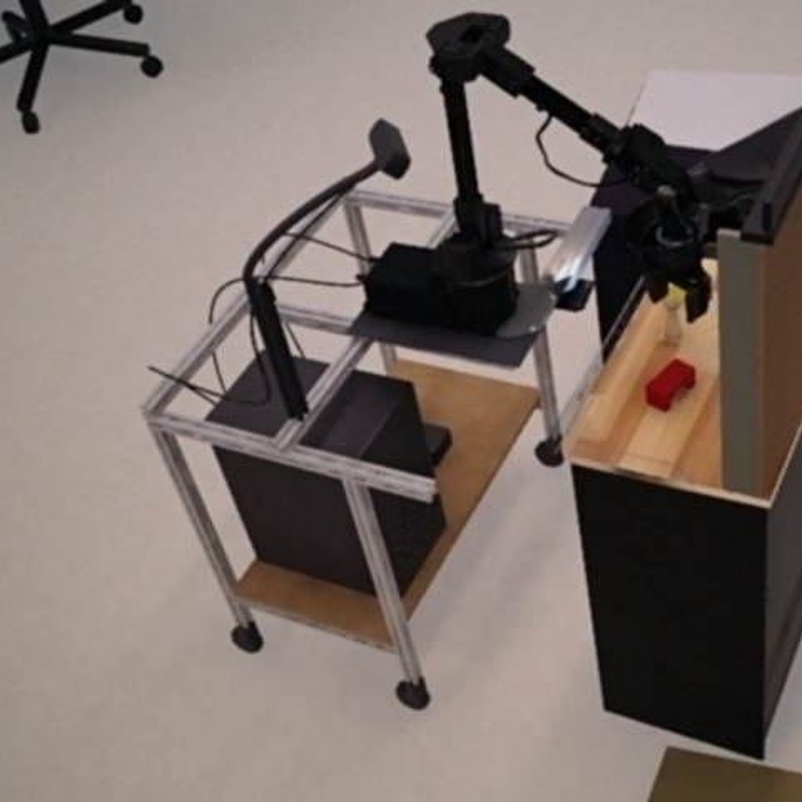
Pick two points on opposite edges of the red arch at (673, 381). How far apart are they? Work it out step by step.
Actual size ≈ 6.7 cm
Edge pixels: (649, 404), (690, 366)
Size in the image = √((690 − 649)² + (404 − 366)²) = 56 px
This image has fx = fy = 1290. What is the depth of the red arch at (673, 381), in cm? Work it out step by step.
Distance = focal length × actual size ÷ size in the image = 1290 × 6.7 ÷ 56 = 154.3 cm
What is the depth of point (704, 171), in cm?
190.3
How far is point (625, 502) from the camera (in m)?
1.525
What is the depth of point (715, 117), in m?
2.071
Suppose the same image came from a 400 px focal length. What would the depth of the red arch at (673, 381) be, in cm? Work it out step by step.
Distance = focal length × actual size ÷ size in the image = 400 × 6.7 ÷ 56 = 47.9 cm
